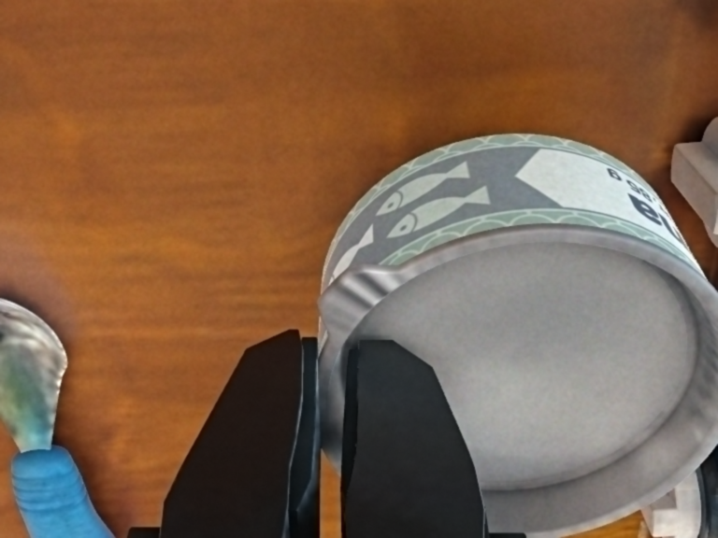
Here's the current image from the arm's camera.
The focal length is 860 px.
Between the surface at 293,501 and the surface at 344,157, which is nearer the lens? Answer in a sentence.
Comparing the surface at 344,157 with the surface at 293,501, the nearer to the camera is the surface at 293,501.
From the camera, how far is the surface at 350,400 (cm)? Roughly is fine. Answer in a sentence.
Relative to the camera, the surface at 350,400 sits at a depth of 12 cm.
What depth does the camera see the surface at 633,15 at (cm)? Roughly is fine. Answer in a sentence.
From the look of it, the surface at 633,15 is 17 cm from the camera.
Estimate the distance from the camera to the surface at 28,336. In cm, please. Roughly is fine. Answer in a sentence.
Seen from the camera, the surface at 28,336 lies at a depth of 22 cm.
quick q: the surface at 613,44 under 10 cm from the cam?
No.
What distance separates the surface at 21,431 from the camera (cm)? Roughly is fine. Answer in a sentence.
Along the camera's viewing axis, the surface at 21,431 is 23 cm out.
